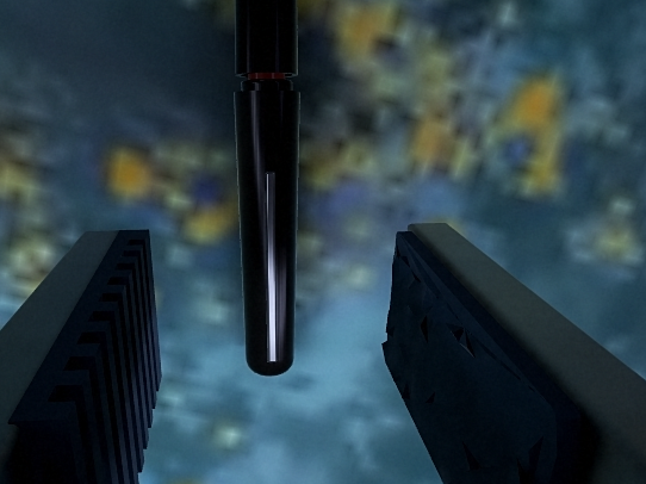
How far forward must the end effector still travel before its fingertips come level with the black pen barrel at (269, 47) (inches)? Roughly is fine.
Approx. 1 inch
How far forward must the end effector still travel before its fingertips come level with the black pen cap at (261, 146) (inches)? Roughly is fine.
Approx. 1 inch
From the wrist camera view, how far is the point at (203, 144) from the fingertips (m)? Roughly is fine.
Approx. 0.04 metres
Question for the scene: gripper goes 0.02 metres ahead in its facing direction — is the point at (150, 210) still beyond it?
Yes
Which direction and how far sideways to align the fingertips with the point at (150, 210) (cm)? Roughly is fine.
Left 2 centimetres
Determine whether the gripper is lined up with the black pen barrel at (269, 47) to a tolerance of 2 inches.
Yes
